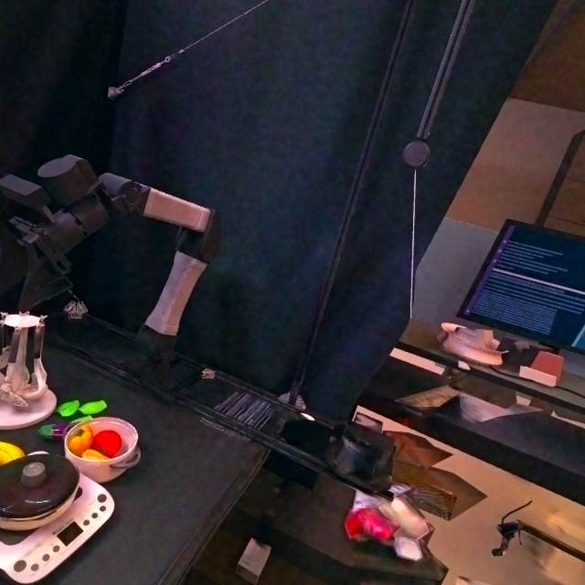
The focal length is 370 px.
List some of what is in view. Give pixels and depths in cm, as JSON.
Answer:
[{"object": "toy bell pepper", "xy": [77, 447], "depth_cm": 63.4}, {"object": "lidded toy pan", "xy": [45, 494], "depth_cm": 51.0}, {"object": "hanging kitchen utensil", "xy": [15, 336], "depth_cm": 66.5}, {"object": "lidded frying pan", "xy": [16, 525], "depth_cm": 47.9}]

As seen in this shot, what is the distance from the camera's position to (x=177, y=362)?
42.38 inches

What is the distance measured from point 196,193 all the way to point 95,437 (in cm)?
64.9

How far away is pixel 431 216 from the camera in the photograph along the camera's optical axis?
88.7cm

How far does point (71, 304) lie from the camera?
45.87 inches

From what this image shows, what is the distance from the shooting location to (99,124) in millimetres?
1022

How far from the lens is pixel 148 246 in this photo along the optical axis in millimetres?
1087

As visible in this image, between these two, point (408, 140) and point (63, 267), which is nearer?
point (63, 267)

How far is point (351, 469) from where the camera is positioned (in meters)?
0.81

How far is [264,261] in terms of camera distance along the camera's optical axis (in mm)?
1010

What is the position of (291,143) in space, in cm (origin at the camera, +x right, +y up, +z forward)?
(-0.3, 36.7, 91.8)

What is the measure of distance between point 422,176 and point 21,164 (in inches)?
37.65

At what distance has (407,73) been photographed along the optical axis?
32.91 inches

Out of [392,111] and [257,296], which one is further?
[257,296]

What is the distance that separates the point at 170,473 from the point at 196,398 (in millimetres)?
261

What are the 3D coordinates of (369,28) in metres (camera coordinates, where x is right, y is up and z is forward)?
(0.169, 0.577, 0.812)

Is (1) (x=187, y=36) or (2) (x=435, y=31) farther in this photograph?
(1) (x=187, y=36)

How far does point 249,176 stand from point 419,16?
20.40 inches
